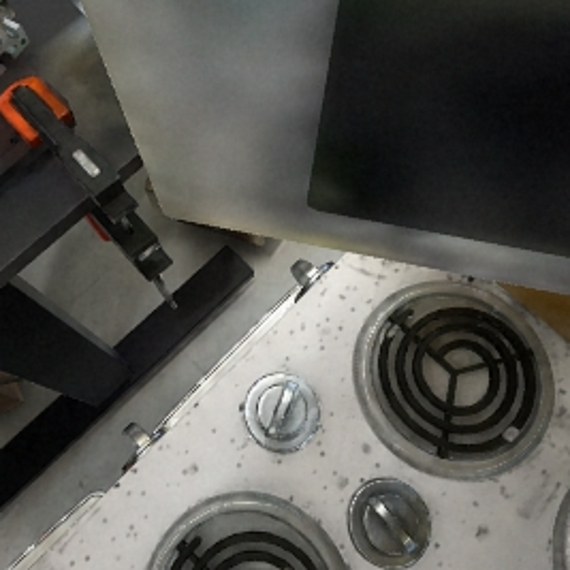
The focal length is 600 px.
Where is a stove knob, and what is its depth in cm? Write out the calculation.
Position in the image: (389, 513)
Edges: (361, 521), (417, 526)
Size in pixels = sqrt((417 - 361)^2 + (526 - 521)^2) = 56 px
True size ≈ 3.5 cm
Depth = focal length * true size / size in pixels = 600 * 3.5 / 56 = 37.5 cm
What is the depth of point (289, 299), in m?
0.58
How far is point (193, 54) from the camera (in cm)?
13.1
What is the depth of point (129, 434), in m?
0.46
